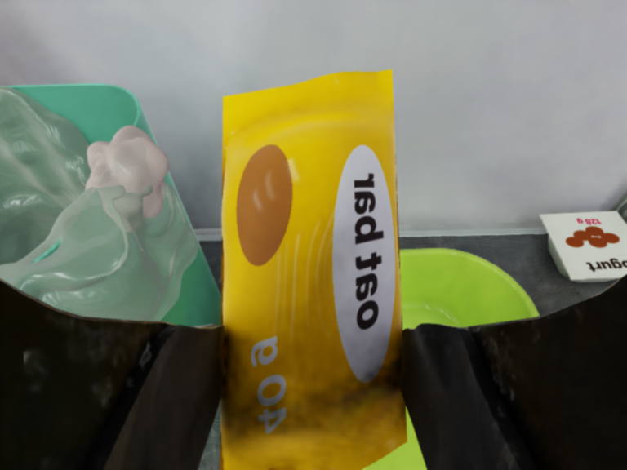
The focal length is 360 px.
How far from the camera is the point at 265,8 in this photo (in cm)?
31.0

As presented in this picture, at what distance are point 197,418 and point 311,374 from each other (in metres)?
0.03

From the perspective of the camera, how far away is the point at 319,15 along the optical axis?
31.4cm

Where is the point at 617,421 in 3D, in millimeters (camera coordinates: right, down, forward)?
(30, 19, 36)

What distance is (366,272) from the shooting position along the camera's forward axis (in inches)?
3.86

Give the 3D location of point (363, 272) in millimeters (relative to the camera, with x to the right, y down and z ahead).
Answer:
(14, 10, 98)

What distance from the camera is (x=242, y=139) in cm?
11.8

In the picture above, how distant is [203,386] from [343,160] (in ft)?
0.23

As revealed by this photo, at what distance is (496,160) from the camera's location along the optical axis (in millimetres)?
437

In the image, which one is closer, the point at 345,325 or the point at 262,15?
the point at 345,325

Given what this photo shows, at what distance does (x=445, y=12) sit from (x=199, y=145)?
289mm

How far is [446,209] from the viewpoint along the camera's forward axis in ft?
1.67

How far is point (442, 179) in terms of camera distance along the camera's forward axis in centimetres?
46.3

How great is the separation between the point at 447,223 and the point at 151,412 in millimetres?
522

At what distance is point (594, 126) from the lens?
396 millimetres

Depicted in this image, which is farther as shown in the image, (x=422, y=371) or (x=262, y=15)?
(x=262, y=15)

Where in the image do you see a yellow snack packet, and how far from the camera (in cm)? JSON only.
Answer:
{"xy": [286, 254], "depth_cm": 9.2}

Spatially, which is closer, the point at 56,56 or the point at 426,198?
the point at 56,56

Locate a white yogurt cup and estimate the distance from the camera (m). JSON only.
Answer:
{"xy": [576, 246], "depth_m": 0.430}
